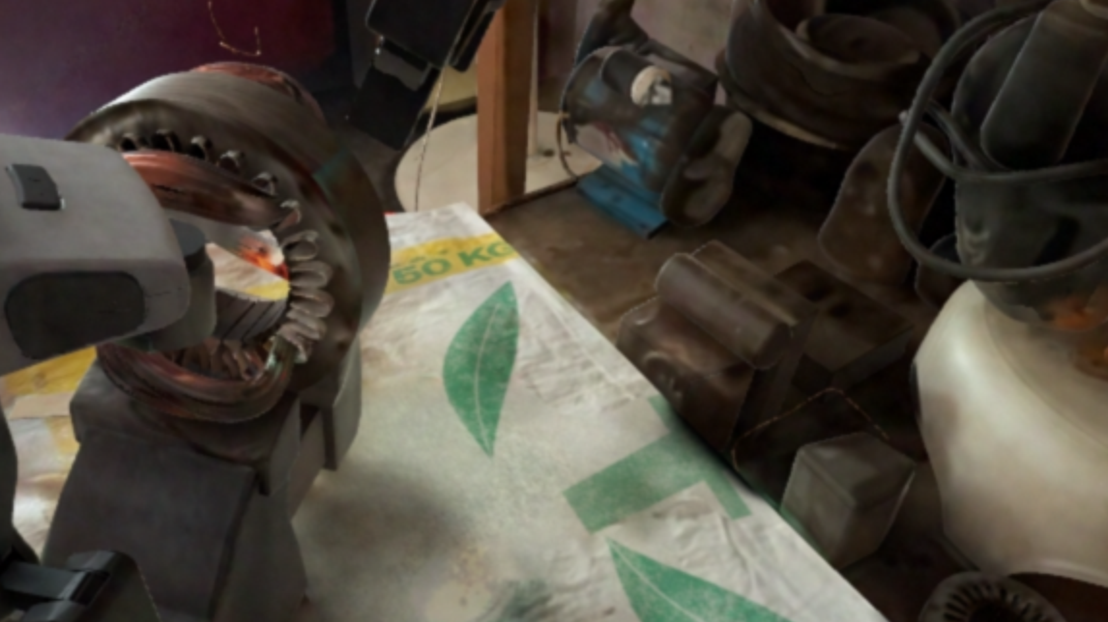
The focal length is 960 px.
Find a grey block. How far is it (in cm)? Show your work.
Position in the image: (828, 487)
Opposite edges: (791, 471), (893, 522)
Span in pixels = sqrt((893 - 791)^2 + (522 - 471)^2) = 114 px
Real span: about 8.2 cm
Distance from the camera = focal length * real span / span in pixels = 960 * 8.2 / 114 = 69.1 cm
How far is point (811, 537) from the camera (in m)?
0.709
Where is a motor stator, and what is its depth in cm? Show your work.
Position in the image: (275, 130)
Opposite edges: (93, 112), (339, 362)
Span in pixels = sqrt((339 - 93)^2 + (362 - 112)^2) = 351 px
Real span: about 14.7 cm
Distance from the camera = focal length * real span / span in pixels = 960 * 14.7 / 351 = 40.2 cm
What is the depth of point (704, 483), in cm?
64.3
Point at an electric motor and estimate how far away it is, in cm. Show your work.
Position in the image: (683, 167)
Opposite edges: (574, 64), (723, 206)
Span in pixels = sqrt((723 - 574)^2 + (206 - 64)^2) = 206 px
Real span: about 21.5 cm
Distance from the camera = focal length * real span / span in pixels = 960 * 21.5 / 206 = 100.2 cm
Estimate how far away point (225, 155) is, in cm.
38.9
